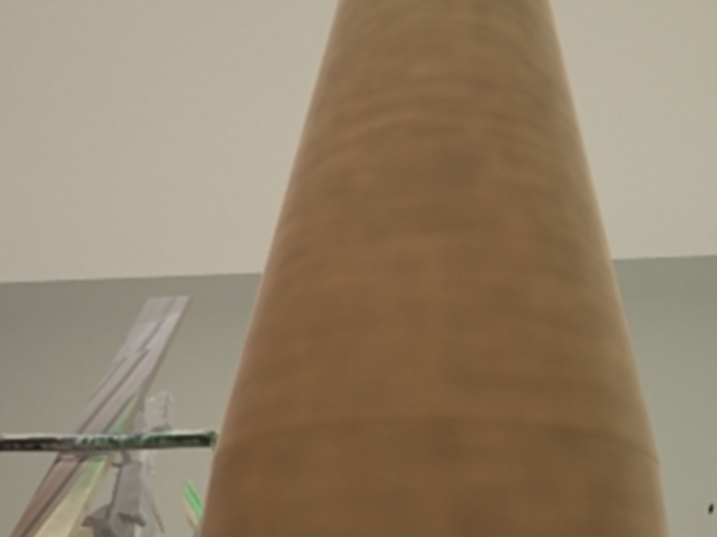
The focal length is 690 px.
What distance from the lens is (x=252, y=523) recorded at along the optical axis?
84mm

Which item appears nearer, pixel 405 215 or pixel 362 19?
pixel 405 215

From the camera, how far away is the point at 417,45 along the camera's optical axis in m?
0.116

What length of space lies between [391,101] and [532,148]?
2.4 centimetres

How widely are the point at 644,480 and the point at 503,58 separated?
7.2cm

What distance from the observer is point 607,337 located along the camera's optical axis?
0.094 meters

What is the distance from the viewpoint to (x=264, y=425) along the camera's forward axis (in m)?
0.090

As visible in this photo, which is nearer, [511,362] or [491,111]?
[511,362]

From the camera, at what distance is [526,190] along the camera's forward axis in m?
0.100

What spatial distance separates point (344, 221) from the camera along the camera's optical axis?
101mm

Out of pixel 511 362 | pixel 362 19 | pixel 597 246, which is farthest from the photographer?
pixel 362 19

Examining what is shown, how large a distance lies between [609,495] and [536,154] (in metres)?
0.052

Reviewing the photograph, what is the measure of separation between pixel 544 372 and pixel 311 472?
0.030 m

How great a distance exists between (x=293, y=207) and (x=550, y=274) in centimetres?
4.4

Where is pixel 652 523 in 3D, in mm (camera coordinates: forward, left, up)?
(84, -37, -32)

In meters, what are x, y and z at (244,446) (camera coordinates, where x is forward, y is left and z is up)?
(0.091, 0.014, -0.022)

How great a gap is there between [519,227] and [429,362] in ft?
0.084

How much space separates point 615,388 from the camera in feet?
0.293

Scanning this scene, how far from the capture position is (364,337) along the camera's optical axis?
0.088 m

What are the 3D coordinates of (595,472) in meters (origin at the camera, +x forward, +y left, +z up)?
(0.080, -0.029, -0.024)

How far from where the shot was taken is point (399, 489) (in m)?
0.077

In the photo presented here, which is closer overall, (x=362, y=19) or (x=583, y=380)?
(x=583, y=380)

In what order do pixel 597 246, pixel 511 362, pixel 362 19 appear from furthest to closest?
pixel 362 19 > pixel 597 246 > pixel 511 362
